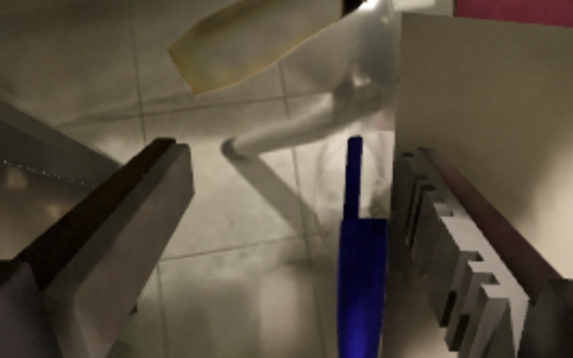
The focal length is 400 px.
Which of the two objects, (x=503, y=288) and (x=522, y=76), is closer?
(x=503, y=288)

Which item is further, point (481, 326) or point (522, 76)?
point (522, 76)

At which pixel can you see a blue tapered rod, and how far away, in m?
(353,279), 0.079 m

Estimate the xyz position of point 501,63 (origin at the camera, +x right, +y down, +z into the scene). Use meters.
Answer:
(0.050, -0.026, 0.094)

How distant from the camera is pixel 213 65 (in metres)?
0.085

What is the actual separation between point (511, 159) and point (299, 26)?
0.056 metres

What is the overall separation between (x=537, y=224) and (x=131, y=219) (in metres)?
0.083

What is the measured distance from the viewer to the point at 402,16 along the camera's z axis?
0.318ft

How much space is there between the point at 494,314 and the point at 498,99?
6.9cm

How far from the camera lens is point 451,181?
0.206ft

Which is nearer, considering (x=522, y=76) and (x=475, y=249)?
(x=475, y=249)

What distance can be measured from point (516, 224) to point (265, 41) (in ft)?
0.221

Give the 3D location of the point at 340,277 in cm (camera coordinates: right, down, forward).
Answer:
(1.1, 2.1, 8.2)

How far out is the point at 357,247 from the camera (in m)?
0.080

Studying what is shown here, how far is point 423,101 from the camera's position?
0.092m

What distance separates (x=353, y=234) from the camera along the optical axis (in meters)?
0.081

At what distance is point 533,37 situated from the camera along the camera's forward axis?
0.312ft

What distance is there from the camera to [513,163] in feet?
0.292
